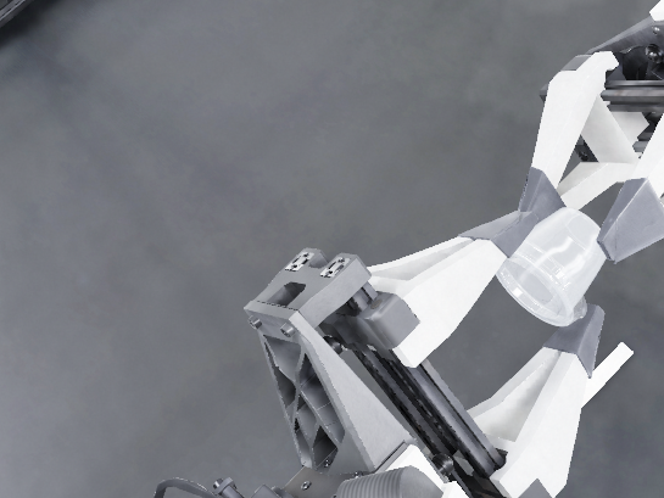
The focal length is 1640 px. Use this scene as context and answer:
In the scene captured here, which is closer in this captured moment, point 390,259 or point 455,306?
point 455,306

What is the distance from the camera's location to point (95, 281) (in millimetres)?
892

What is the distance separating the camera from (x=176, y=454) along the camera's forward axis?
2.759 feet

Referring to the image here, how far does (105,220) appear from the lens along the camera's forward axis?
91.0 cm

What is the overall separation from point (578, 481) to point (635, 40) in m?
0.231

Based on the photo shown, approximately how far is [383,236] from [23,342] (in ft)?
0.663

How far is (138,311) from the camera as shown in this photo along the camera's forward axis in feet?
2.893

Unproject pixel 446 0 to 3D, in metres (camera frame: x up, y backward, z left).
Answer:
(0.147, -0.965, -0.068)

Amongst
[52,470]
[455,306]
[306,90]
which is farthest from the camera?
[306,90]

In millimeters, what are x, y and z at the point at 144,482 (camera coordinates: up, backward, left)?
(-119, -835, 96)

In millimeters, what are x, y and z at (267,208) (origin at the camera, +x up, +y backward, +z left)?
(22, -906, 36)

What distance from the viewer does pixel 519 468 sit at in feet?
2.068

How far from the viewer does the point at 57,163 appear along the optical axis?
0.930 meters

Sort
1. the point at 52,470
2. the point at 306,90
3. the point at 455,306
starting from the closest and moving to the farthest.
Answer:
the point at 455,306 → the point at 52,470 → the point at 306,90

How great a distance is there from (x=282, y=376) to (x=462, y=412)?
0.071 m

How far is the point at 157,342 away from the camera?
87.2cm

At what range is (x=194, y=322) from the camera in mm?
876

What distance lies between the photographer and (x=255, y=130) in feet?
3.055

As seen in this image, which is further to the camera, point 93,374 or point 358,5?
point 358,5

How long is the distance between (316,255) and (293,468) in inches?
9.24

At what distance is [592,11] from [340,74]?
15.2cm

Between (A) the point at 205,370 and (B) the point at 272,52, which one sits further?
(B) the point at 272,52

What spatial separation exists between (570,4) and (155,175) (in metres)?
0.263
